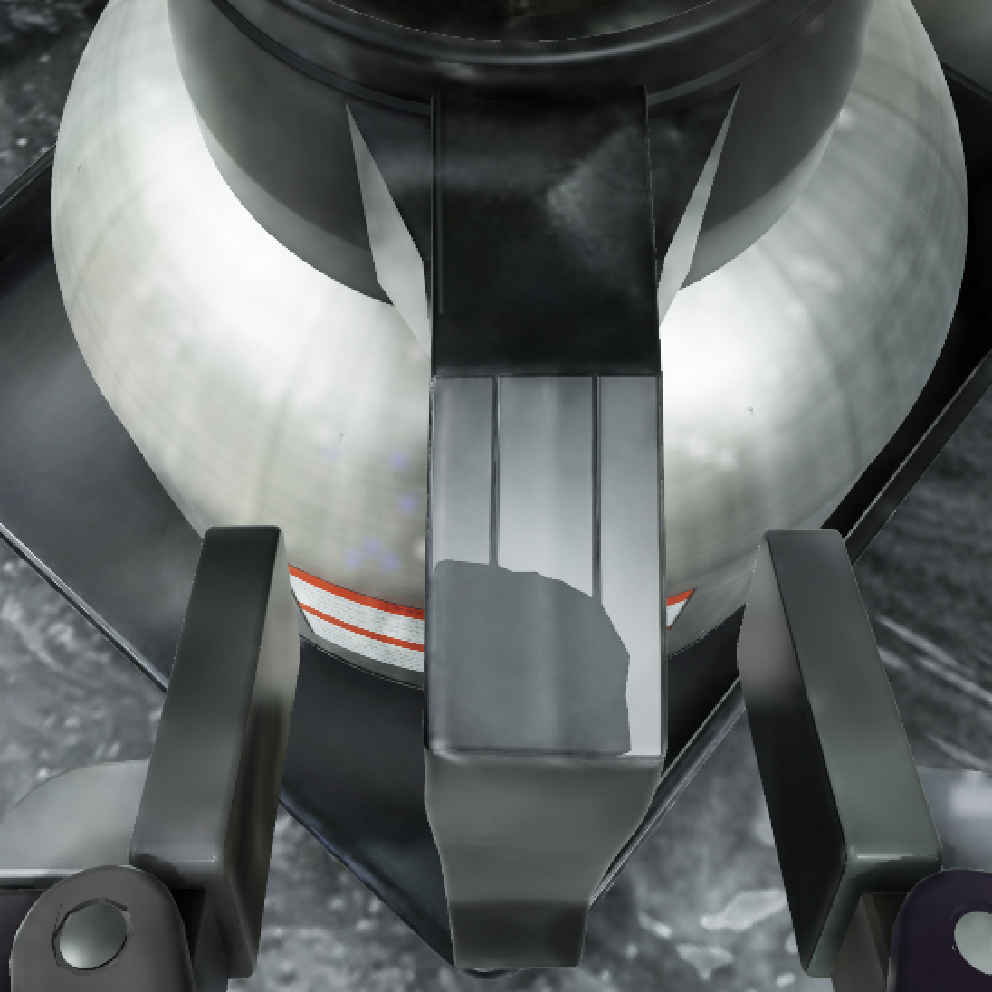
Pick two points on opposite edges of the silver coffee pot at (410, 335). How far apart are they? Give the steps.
True span ≈ 12.7 cm
Edges: (108, 405), (914, 405)
Span in pixels = 914 − 108 = 806 px
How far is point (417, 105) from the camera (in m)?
0.131
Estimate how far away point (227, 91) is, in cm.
14.8
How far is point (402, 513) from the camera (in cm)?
17.4
